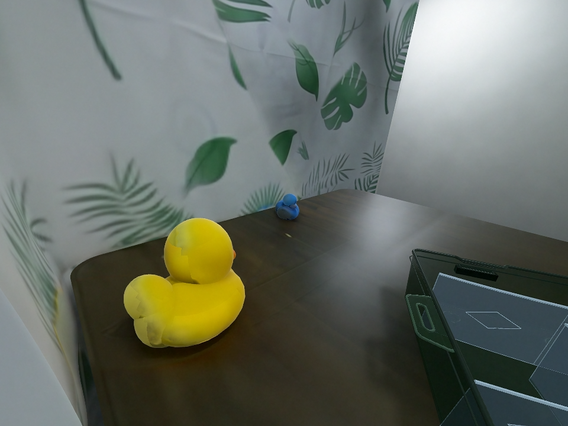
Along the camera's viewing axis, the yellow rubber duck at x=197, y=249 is 16.9cm out.
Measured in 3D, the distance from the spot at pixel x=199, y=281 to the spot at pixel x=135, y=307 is 4.5cm.
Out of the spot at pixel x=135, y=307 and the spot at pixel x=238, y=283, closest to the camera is the spot at pixel x=135, y=307.
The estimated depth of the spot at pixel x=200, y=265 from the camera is 16.9cm.
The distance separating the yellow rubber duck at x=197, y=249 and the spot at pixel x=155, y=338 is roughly 6.4cm.
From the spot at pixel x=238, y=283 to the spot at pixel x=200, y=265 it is 4.3cm.
